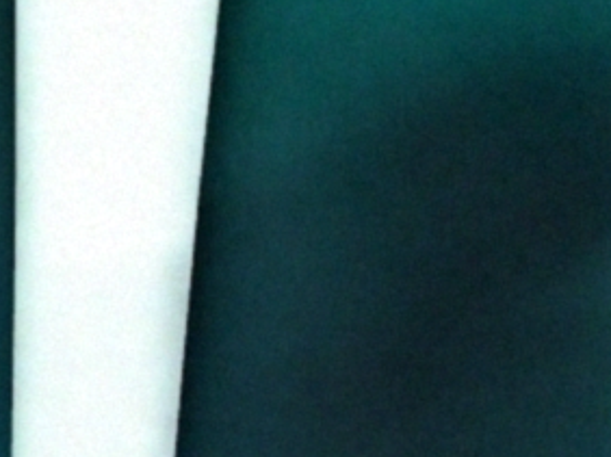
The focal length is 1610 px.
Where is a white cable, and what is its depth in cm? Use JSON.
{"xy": [118, 161], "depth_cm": 10.3}
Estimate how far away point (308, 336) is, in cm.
12.6
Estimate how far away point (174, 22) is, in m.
0.099
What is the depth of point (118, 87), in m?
0.100
